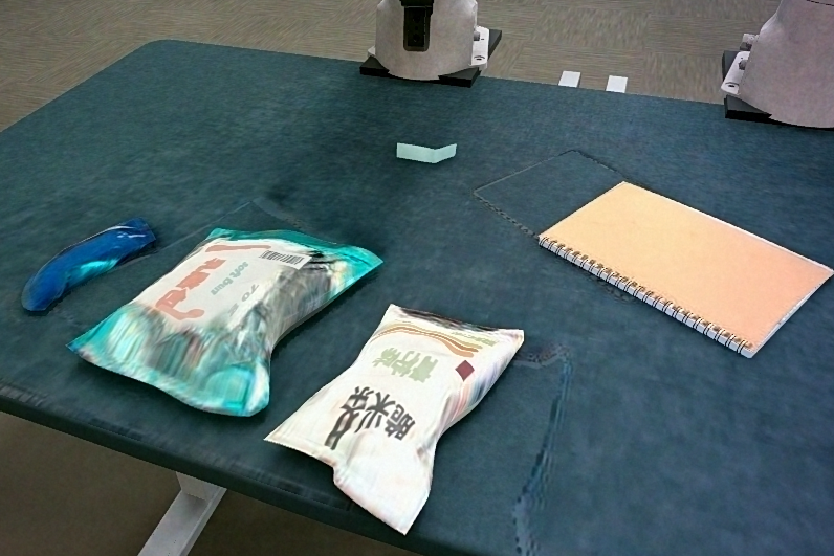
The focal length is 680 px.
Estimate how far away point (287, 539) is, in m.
1.22
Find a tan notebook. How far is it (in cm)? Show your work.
Position in the image: (694, 261)
Edge pixels: (584, 205), (792, 314)
Apparent span = √((792 - 584)² + (314 - 205)²) = 235 px
Physical span ≈ 20.9 cm
Distance from the camera = focal length · physical span / apparent span = 680 · 20.9 / 235 = 60.5 cm
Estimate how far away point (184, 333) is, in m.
0.54
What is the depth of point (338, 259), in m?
0.63
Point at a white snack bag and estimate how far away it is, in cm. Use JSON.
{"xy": [385, 431], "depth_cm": 45.3}
